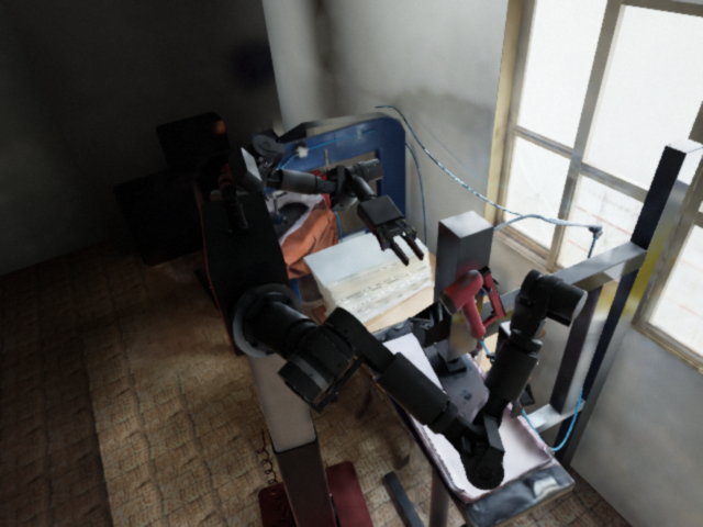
Query: Tell me: the point at (324,331) or the point at (602,363), which is nearer the camera?
Result: the point at (324,331)
Query: Please report the distance between the lens and the staple gun seen at (472,279). Give it in m. Round it.
Result: 1.0 m
Query: Estimate the camera's range to the dark flat platform seen at (486,512). Give it in m. Round it.
Result: 1.2 m
Query: How far from the camera would you say the white foam sheet seen at (322,262) is? Give it in m. Round it.
Result: 1.9 m
Query: Give me the direct distance from the point at (291,311) to the dark flat platform seen at (486,512). Give it in m. Round it.
Result: 0.7 m
Query: is the point at (618,360) further away than 1 m from cam
True or false?
Result: true
Query: The point at (291,311) is how far from the camera? Give it in m. Round it.
Result: 1.0 m
Query: Depth-wise, the point at (589,176) or the point at (338,422): which comes first?
Result: the point at (589,176)
